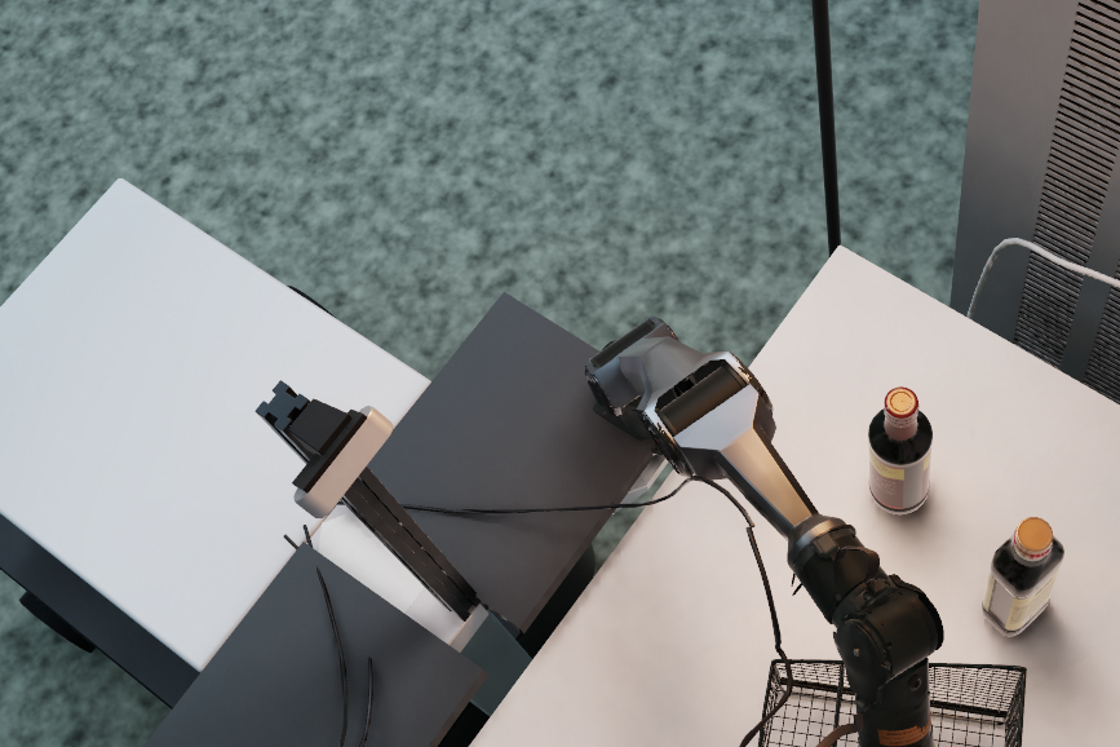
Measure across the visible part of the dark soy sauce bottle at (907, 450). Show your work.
Physical size: about 5.9 cm
Edges: (869, 450), (931, 450)
Size in the image = 931 - 869 = 62 px
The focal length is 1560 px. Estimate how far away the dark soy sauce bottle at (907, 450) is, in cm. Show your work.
Distance = focal length * physical size / size in the image = 1560 * 5.9 / 62 = 148.5 cm
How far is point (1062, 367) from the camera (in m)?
2.096
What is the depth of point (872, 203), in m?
2.670
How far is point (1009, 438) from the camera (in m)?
1.672
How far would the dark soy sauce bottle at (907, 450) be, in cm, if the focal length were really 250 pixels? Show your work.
Distance = focal length * physical size / size in the image = 250 * 5.9 / 62 = 23.8 cm
